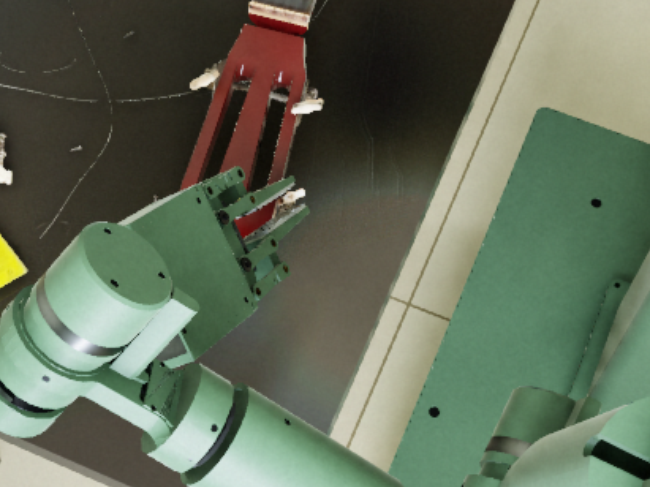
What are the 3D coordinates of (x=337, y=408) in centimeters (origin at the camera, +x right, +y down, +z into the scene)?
(0.9, 12.3, 107.4)

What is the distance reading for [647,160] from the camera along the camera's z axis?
1.641 metres

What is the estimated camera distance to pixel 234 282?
3.071 ft

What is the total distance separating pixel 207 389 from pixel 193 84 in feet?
1.282

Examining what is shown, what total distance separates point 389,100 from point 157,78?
0.193 metres

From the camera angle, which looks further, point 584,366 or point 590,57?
point 590,57

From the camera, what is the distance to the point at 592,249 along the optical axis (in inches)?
62.69

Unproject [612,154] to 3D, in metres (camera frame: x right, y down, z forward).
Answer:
(0.326, -0.101, 1.643)

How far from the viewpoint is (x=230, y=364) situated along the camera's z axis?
108.5 cm

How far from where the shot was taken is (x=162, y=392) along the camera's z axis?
75.5 centimetres

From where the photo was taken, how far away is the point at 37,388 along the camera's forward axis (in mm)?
725

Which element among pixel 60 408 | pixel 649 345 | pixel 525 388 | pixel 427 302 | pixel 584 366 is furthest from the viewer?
pixel 427 302

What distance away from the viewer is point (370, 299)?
111.0cm

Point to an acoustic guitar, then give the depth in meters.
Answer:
(256,54), 1.106 meters

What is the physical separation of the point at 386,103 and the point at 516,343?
44.9 cm

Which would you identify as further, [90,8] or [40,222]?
[90,8]

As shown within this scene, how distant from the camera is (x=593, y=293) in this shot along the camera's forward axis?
1.570 meters

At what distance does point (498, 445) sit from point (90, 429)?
34.7 cm
